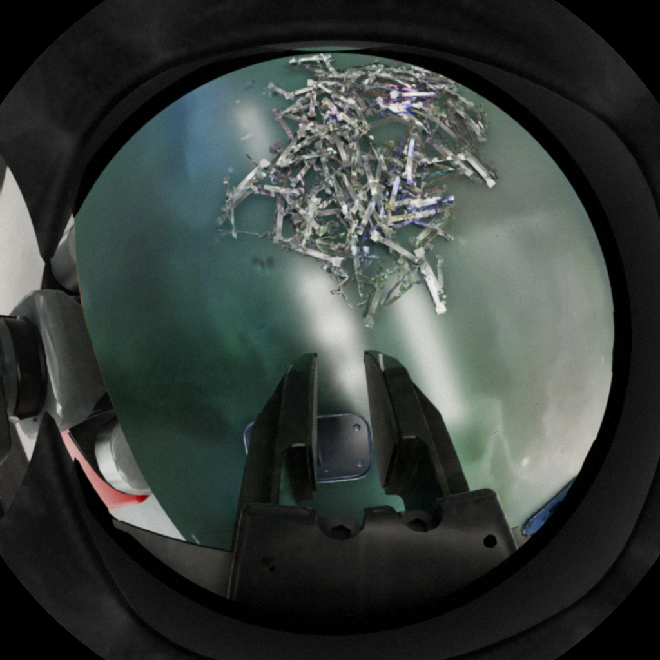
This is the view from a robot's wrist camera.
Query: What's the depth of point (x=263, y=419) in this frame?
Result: 2.7 inches.
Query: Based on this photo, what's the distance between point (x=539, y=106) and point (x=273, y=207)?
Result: 6.0 inches.
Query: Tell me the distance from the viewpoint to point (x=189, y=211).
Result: 5.6 inches.
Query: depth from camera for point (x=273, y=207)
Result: 5.6 inches.
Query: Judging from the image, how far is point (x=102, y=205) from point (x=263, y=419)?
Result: 8.2 inches.
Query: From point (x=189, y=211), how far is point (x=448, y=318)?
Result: 6.5 inches.
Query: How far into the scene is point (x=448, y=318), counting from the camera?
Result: 5.6 inches.
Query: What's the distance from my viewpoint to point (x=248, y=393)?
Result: 5.6 inches.
